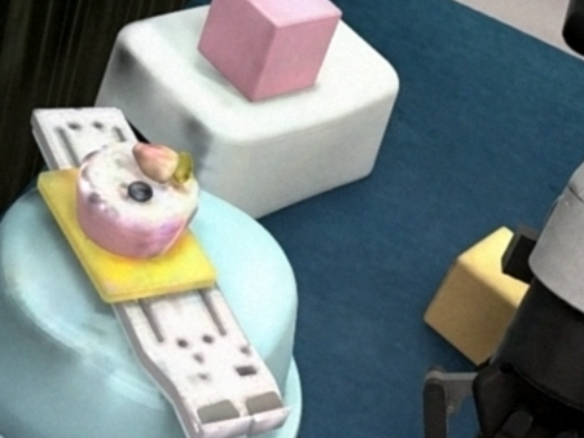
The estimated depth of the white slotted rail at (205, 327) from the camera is 67.2 centimetres.
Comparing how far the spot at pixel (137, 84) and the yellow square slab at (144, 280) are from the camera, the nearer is the yellow square slab at (144, 280).
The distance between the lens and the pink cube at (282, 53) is 87.1 centimetres.
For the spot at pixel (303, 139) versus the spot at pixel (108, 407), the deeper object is the spot at pixel (303, 139).
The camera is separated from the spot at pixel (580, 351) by 56.6 centimetres.
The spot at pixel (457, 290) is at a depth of 87.7 centimetres.
